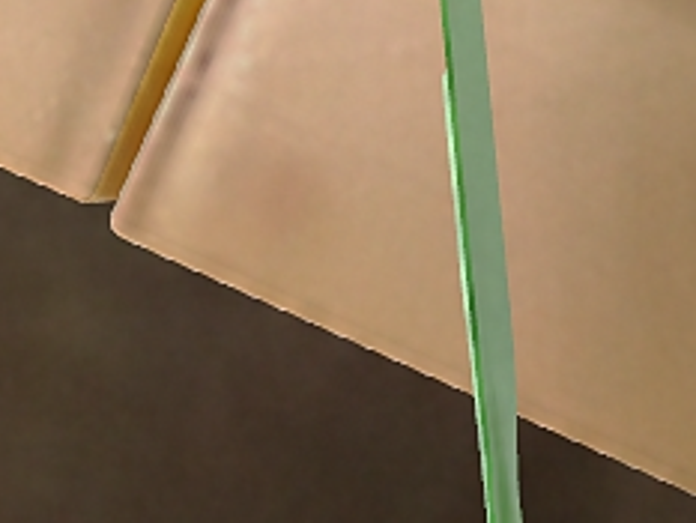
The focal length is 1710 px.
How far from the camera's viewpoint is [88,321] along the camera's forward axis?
1.235 meters

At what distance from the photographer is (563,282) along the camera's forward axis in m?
0.438

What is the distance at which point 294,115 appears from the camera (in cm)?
44.4

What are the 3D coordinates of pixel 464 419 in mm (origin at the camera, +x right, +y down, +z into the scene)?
(83, 112, 1207)

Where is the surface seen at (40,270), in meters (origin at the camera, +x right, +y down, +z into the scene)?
(-0.214, 0.006, 1.237)

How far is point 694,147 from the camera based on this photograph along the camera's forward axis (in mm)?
432

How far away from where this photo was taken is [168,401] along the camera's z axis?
1231mm

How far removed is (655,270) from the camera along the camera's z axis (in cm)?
43.5

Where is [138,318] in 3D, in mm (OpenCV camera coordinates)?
(-146, 40, 1231)

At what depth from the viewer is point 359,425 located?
121.6 centimetres

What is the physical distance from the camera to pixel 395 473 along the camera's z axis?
1.214 m

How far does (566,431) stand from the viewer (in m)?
0.441
